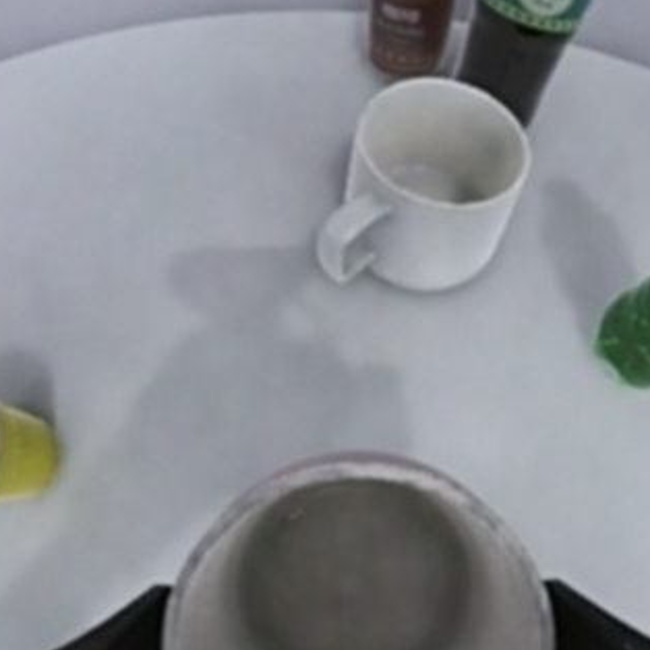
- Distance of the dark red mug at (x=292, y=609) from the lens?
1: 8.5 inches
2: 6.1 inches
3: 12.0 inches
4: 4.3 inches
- 2
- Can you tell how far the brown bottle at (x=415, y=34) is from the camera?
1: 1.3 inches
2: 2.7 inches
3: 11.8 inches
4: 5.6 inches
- 3
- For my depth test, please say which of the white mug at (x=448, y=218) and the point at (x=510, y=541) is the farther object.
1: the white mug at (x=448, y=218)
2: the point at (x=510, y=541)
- 1
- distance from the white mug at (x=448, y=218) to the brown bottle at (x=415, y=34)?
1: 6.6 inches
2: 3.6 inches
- 1
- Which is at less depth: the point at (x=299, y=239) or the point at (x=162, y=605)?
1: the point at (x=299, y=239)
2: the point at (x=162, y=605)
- 2
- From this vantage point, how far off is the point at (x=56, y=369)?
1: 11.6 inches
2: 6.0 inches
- 1
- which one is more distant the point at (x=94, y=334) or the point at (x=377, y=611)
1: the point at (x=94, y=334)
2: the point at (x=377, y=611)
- 1
